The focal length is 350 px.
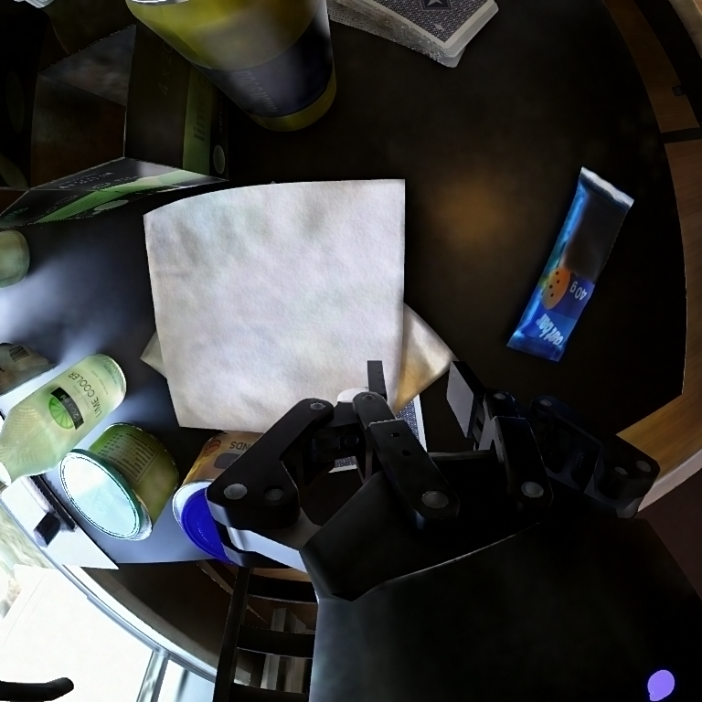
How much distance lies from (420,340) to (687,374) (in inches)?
67.11

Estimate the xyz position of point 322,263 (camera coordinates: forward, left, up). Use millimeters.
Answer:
(203, 17, 52)

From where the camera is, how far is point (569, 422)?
0.347ft

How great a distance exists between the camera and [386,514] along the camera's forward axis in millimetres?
77

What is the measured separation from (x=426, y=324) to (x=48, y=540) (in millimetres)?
507

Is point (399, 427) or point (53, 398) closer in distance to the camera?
point (399, 427)

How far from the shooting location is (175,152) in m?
0.120

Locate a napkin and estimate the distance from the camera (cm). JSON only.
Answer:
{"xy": [424, 353], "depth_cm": 22.8}

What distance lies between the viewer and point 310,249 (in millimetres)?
201

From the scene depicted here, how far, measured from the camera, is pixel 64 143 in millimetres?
100

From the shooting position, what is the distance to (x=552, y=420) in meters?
0.112

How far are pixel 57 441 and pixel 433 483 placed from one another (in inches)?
8.47

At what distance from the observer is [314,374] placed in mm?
230

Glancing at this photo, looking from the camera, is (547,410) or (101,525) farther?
(101,525)

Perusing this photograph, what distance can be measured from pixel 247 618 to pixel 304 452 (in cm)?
187.8

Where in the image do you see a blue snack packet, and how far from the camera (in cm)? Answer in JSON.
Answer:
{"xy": [589, 235], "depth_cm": 18.3}

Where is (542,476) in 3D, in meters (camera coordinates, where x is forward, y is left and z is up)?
(0.076, -0.049, -0.032)

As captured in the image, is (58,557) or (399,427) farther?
(58,557)

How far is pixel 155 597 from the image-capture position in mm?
962
